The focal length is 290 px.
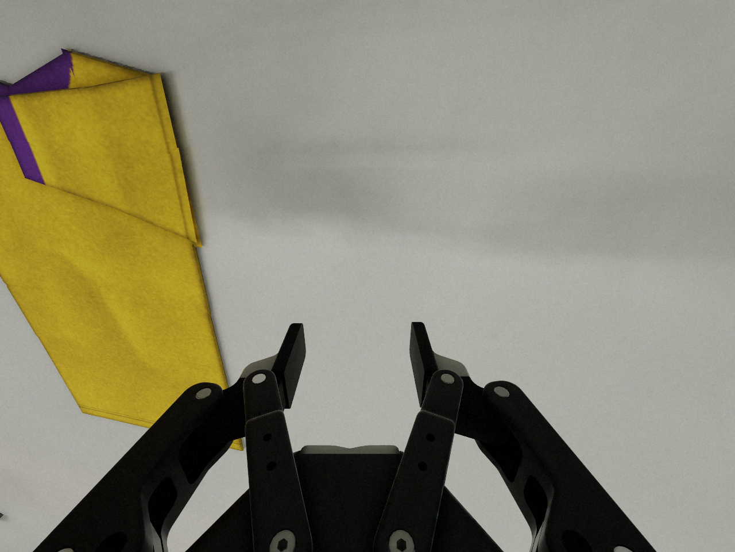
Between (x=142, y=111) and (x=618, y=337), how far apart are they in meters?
0.40

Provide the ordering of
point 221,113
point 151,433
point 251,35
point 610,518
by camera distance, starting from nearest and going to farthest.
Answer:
point 610,518
point 151,433
point 251,35
point 221,113

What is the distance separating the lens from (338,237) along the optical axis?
0.23 metres

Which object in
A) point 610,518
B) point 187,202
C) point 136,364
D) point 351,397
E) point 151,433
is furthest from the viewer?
point 136,364

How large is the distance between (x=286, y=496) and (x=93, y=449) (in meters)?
0.65

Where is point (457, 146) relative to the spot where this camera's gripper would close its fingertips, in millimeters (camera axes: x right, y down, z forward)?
(64, -115, 29)

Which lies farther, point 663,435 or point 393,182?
point 663,435

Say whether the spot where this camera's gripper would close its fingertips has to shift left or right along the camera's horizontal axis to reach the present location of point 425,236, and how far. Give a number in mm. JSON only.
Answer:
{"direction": "right", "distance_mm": 49}

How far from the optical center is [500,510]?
0.33 metres

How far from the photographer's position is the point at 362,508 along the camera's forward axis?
74 mm

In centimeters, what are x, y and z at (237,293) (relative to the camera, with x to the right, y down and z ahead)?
(-12.5, 1.7, 28.0)

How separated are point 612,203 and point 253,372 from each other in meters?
0.23

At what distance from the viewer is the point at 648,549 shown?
0.06 m

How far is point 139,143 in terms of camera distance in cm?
22.6

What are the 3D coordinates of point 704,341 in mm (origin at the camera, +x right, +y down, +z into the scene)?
(242, 47, 209)

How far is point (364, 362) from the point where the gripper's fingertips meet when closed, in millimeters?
133

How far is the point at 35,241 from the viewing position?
300 millimetres

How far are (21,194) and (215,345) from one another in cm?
22.9

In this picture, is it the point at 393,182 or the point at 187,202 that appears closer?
the point at 393,182

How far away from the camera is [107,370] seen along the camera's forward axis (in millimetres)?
370

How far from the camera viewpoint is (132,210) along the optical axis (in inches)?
9.97

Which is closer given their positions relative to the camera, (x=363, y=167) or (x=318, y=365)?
(x=363, y=167)

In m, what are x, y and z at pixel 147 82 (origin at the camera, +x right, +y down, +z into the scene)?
(-0.155, -0.136, 0.205)

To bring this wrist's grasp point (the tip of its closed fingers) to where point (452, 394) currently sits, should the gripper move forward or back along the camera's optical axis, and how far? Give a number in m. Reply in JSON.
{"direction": "back", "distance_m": 0.057}

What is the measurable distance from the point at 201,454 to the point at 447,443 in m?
0.09

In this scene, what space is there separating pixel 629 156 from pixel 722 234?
0.258 ft

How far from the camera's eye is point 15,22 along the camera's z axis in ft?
0.71
